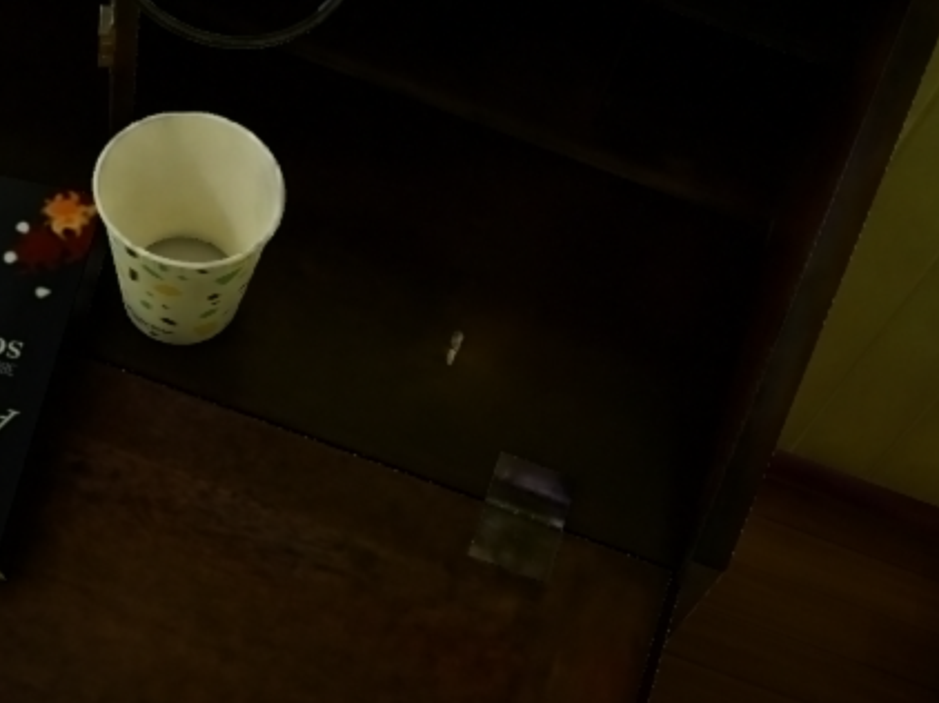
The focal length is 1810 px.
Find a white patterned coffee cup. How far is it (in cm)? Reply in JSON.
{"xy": [190, 205], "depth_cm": 94.4}
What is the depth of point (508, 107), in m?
1.066
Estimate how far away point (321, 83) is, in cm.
105.2
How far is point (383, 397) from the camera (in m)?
0.949
